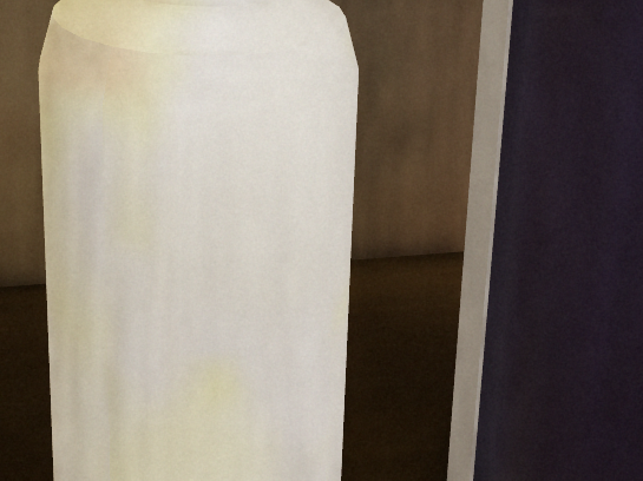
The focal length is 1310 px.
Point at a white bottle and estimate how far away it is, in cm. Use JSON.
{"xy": [178, 297], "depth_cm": 16.0}
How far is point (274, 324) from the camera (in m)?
0.16
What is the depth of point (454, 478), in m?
0.28
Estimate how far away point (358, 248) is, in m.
0.40
